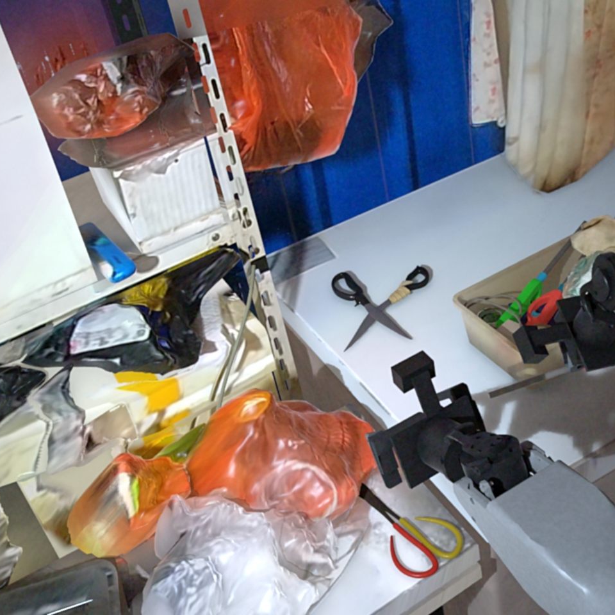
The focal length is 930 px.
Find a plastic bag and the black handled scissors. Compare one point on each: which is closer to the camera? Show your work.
Plastic bag: pixel (82, 95), depth ≈ 112.7 cm
Black handled scissors: pixel (377, 312), depth ≈ 155.5 cm
Compare the depths: 112.7 < 155.5
Closer: plastic bag
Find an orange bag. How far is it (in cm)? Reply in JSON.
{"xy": [254, 443], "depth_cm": 124.9}
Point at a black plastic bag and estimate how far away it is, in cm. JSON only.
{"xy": [145, 329], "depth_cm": 132.3}
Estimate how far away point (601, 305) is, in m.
1.066
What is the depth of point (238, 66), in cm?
125.0
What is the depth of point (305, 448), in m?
1.260
